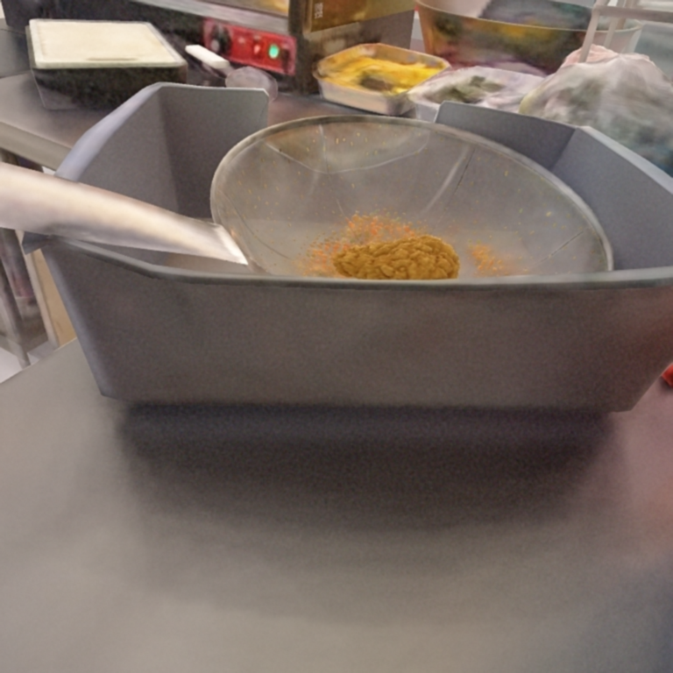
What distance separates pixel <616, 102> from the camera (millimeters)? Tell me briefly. Looks like 821 millimeters.
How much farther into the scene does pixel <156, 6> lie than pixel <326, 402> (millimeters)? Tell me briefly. Around 916 millimeters deeper.
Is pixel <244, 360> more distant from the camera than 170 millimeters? yes
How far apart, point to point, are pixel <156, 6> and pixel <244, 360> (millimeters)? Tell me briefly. Somewhere around 1260 millimeters.
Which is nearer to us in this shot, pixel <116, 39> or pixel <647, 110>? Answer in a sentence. Pixel <647, 110> is closer.
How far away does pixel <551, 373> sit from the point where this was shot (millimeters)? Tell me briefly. Estimated at 336 millimeters.
